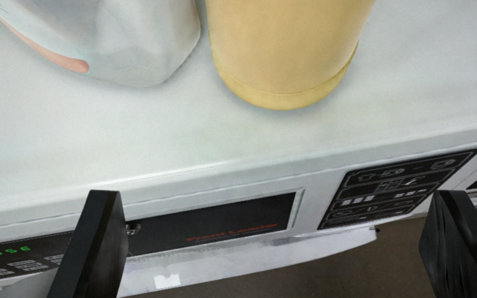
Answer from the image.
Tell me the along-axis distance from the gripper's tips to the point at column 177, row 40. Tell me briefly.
Approximately 16.4cm.
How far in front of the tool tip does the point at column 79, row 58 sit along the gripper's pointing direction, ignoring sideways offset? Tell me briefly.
Around 17.2cm to go.
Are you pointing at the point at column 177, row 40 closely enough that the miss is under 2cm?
nope
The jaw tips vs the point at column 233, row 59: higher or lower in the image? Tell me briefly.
In the image, the jaw tips appear lower than the point at column 233, row 59.
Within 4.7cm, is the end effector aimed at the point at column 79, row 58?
nope
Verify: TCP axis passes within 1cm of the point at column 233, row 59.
nope
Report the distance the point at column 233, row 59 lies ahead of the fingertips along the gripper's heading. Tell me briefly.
Estimated 14.8cm.
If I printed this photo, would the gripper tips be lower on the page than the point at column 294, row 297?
Nope.
